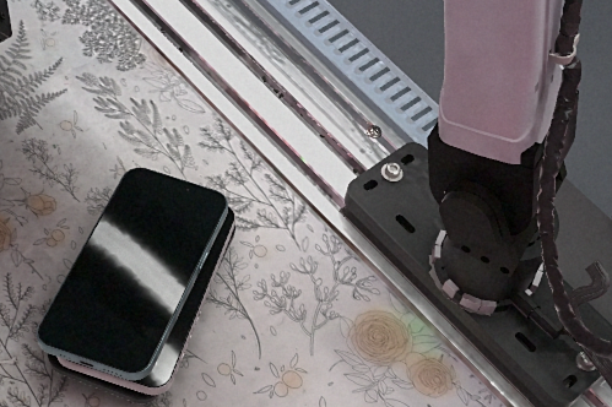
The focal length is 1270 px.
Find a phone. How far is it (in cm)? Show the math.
Pixel: (131, 250)
Edges: (82, 247), (186, 297)
Size in pixels = √((186 - 82)² + (297 - 247)²) = 115 px
True size ≈ 7.3 cm
Depth = focal length · true size / size in pixels = 1270 · 7.3 / 115 = 80.6 cm
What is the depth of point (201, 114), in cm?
88.1
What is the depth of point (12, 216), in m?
0.814
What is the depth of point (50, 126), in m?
0.856
